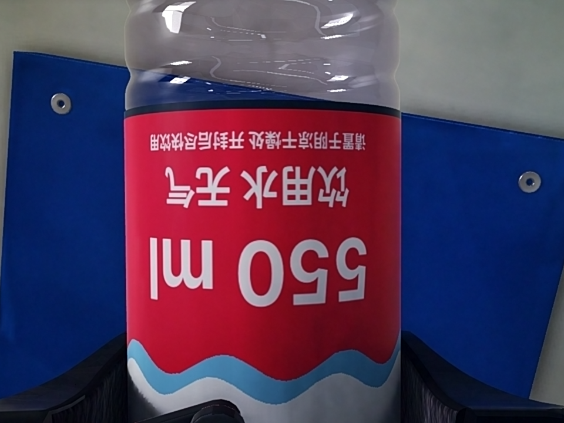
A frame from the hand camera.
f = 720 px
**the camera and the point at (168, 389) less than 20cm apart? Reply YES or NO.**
YES

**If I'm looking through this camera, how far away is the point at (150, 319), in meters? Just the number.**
0.146

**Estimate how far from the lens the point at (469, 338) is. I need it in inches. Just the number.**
9.5

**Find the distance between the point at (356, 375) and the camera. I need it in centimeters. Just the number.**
14.3

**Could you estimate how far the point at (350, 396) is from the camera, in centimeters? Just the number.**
14.2

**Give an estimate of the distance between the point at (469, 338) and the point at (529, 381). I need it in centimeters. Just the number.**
2.6

